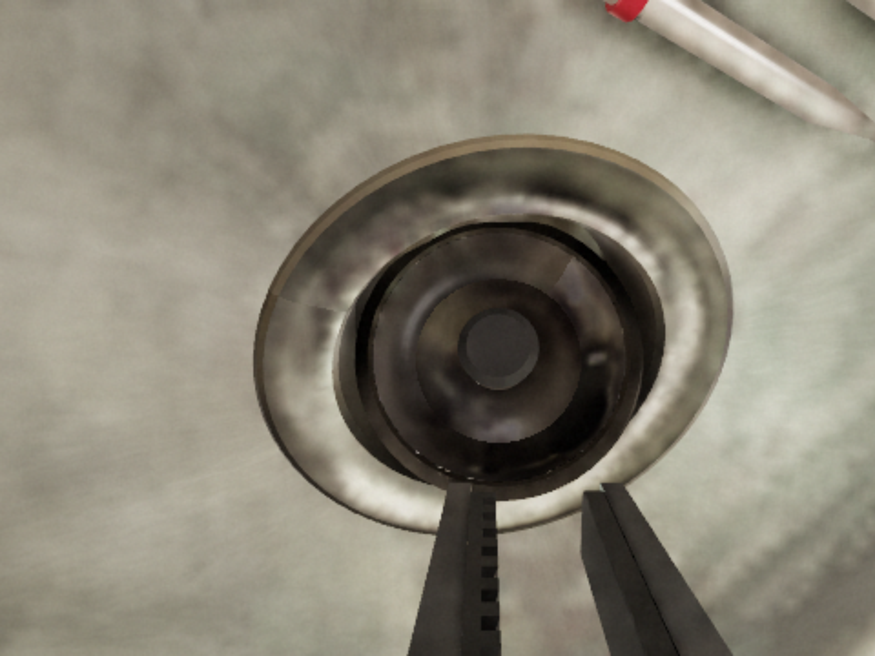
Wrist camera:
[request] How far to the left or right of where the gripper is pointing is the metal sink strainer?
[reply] 1.1 cm left
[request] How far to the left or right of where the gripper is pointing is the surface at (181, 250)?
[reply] 5.6 cm left
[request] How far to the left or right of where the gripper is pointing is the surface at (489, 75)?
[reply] 0.7 cm left
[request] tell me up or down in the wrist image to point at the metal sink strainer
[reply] Up
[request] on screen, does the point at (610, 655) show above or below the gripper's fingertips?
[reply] Below
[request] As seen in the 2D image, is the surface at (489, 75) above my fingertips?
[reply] Yes
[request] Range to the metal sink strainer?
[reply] Approx. 10.9 cm
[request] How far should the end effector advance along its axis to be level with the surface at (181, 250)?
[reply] Approx. 0.6 cm
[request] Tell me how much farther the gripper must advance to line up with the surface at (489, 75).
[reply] Approx. 0.6 cm
